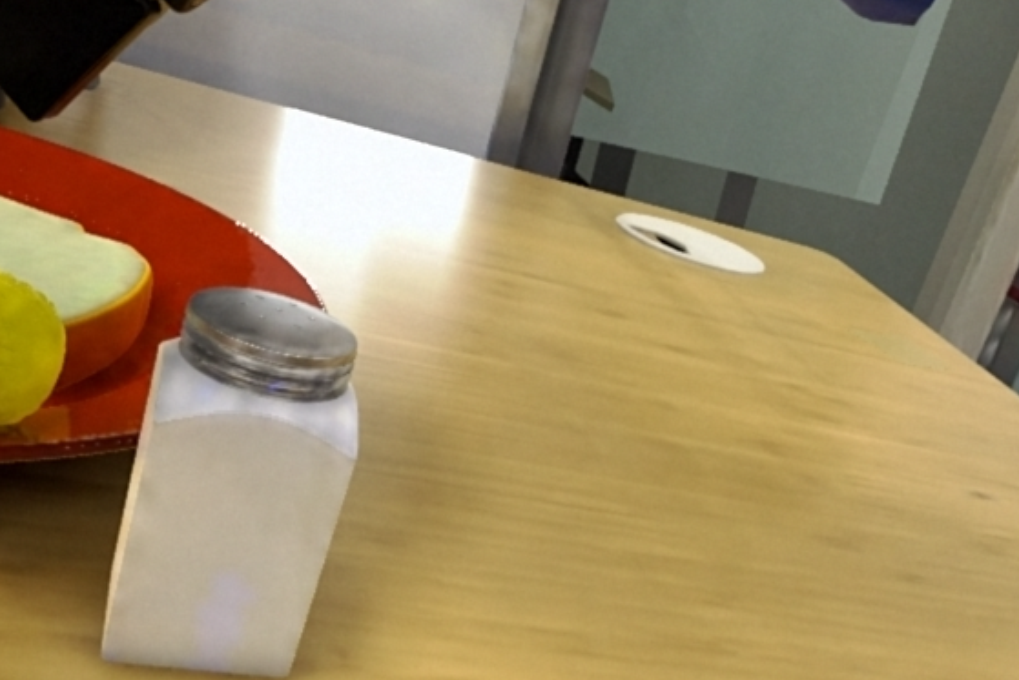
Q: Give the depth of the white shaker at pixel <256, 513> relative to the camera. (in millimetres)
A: 221 millimeters
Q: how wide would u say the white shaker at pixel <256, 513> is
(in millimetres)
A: 36 millimeters
